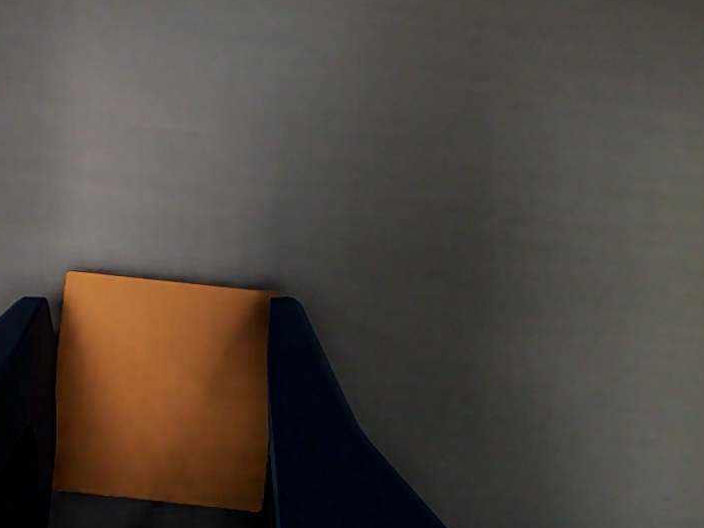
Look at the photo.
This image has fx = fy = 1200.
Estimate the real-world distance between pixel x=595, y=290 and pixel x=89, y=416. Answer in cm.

6.2 centimetres

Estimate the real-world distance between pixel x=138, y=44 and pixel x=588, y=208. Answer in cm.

5.7 centimetres

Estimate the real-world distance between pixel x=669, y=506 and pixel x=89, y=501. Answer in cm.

6.9 centimetres

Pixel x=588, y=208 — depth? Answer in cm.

14.4 centimetres

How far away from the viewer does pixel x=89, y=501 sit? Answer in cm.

14.2 centimetres

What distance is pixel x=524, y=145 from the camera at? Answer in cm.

14.4 centimetres

